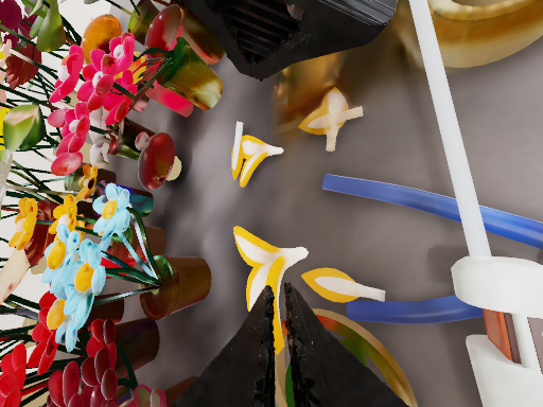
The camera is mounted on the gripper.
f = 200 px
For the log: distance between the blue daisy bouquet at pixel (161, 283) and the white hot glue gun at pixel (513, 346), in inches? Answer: 8.5 inches.
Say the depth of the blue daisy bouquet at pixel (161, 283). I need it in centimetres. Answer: 17.6 centimetres.
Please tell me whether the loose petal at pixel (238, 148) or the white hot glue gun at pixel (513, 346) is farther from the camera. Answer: The loose petal.
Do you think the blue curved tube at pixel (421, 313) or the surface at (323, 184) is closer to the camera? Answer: The blue curved tube at pixel (421, 313).
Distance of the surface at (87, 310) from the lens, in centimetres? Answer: 10.4 centimetres.
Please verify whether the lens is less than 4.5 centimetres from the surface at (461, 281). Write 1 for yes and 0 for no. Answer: 0
